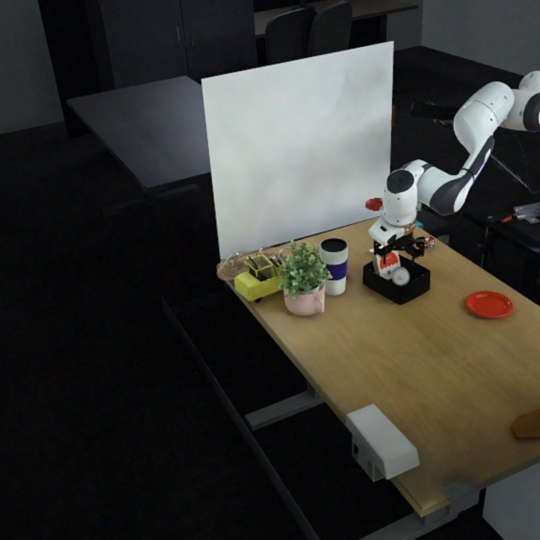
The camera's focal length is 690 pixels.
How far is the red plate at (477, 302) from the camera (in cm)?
198.2
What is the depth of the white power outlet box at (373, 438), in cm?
161.0
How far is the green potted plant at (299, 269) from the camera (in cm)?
201.4
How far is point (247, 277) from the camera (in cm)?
213.9
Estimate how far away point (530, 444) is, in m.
1.574
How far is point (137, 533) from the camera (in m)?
2.286
